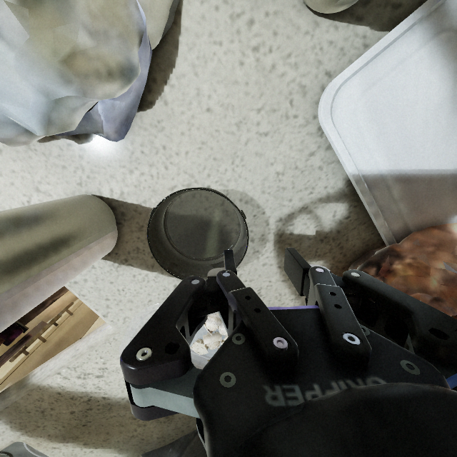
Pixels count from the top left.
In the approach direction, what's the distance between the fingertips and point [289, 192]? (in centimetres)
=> 9 cm
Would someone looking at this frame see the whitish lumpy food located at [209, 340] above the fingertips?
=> No
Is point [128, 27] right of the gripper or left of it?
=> Left
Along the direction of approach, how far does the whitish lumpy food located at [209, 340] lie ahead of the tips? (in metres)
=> 0.08 m
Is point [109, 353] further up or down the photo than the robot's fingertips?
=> Down
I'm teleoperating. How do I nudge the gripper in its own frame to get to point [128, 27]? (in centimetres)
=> Left by 10 cm / up by 18 cm / forward by 5 cm
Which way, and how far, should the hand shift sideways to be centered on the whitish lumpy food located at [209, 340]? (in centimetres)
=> Left by 5 cm
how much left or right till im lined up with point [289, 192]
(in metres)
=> Right by 0.06 m
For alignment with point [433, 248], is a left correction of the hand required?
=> No
